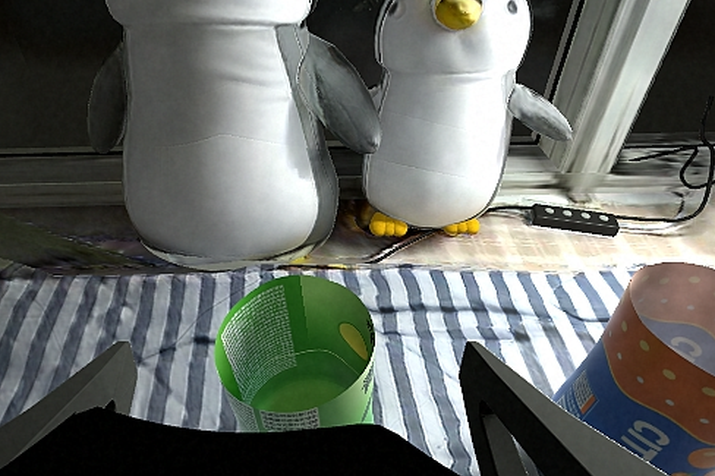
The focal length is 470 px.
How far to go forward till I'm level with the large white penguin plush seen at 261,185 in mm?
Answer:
roughly 218 millimeters
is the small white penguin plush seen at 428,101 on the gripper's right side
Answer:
yep
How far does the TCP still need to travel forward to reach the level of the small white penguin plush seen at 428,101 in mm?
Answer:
roughly 251 millimeters
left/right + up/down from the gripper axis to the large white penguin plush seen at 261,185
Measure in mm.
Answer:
29 millimeters left, 57 millimeters down
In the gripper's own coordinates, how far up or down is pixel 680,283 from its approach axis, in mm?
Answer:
29 millimeters down
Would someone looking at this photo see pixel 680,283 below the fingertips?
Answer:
nope
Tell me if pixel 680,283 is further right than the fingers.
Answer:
yep
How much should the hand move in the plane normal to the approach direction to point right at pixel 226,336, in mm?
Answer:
30 millimeters left, 41 millimeters down
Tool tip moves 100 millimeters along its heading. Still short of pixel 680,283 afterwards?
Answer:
nope
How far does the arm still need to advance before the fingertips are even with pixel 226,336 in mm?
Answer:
roughly 49 millimeters
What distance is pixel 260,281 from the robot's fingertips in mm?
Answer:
roughly 224 millimeters
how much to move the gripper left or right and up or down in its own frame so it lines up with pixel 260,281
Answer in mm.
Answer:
31 millimeters left, 122 millimeters down
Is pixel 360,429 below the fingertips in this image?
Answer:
yep
